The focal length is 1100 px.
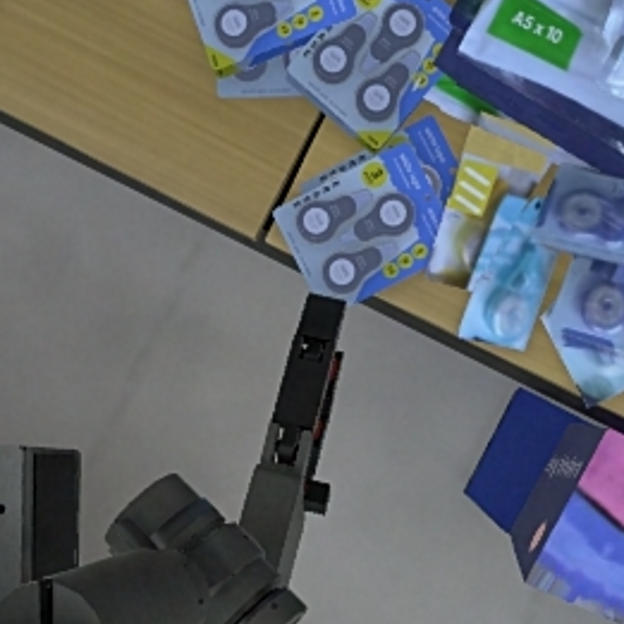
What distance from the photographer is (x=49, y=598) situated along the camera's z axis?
0.604 metres

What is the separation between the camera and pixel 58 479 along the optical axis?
3.693ft

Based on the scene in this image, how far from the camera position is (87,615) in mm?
577

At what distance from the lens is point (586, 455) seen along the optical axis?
1.141m

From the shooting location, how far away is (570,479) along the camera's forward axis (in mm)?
1157

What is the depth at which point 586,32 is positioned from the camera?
1.062 m

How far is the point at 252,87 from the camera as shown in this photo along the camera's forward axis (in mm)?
1249

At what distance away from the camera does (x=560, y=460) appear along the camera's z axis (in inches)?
49.60
